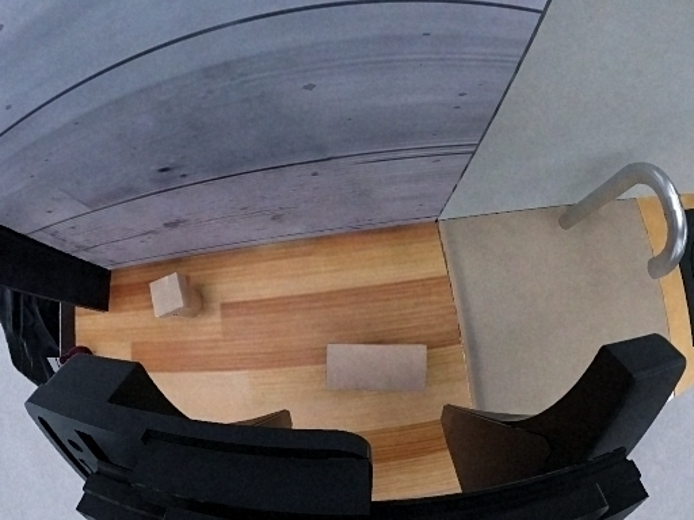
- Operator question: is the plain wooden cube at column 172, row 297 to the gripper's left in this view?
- yes
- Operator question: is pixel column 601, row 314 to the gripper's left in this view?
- no
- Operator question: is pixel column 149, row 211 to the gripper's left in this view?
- yes
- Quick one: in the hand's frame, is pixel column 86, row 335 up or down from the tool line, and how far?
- down: 5.0 cm
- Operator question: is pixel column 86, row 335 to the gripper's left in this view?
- yes
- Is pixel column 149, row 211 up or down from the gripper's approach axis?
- up
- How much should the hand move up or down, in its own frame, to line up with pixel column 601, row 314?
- down: 1.9 cm
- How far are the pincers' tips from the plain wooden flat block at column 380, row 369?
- 4.0 cm
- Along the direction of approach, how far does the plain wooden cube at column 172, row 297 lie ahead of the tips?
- 8.9 cm
